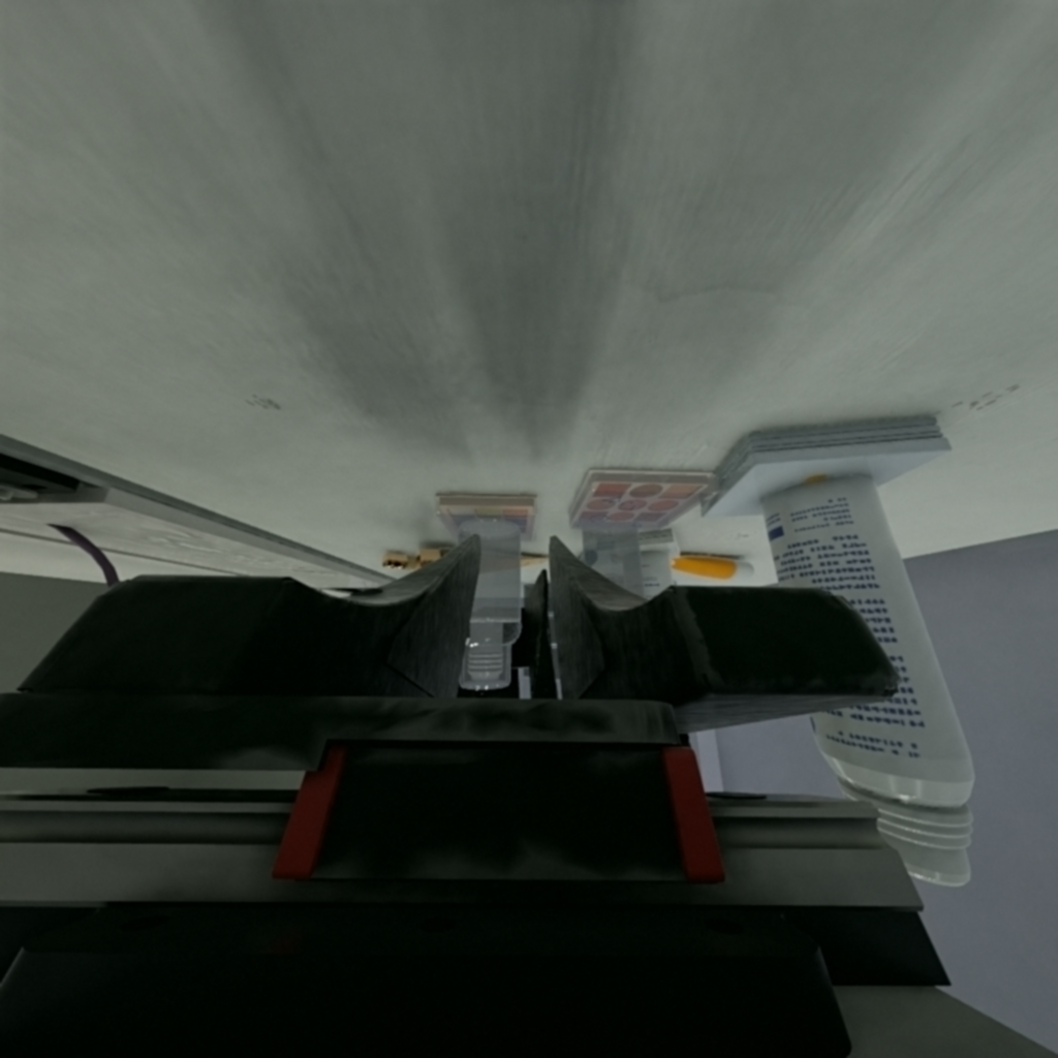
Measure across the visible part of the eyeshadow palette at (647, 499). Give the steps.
Actual size ≈ 7.4 cm
Edges: (575, 498), (704, 500)
Apparent size = √((704 - 575)² + (500 - 498)²) = 129 px
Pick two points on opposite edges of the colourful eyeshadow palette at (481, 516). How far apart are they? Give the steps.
Actual size ≈ 6.5 cm
Edges: (437, 516), (536, 517)
Apparent size = √((536 - 437)² + (517 - 516)²) = 99 px
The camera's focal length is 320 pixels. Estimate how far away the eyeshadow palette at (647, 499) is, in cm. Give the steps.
Distance from the camera = focal length · actual size / apparent size = 320 · 7.4 / 129 = 18.4 cm
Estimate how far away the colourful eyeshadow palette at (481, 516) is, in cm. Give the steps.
Distance from the camera = focal length · actual size / apparent size = 320 · 6.5 / 99 = 21.0 cm
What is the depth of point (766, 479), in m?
0.152
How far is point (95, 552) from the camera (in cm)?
24.1
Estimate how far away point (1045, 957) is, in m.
0.303
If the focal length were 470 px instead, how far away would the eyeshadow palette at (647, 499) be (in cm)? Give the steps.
Distance from the camera = focal length · actual size / apparent size = 470 · 7.4 / 129 = 27.0 cm
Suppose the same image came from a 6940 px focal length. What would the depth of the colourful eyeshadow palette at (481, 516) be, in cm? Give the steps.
Distance from the camera = focal length · actual size / apparent size = 6940 · 6.5 / 99 = 455.7 cm
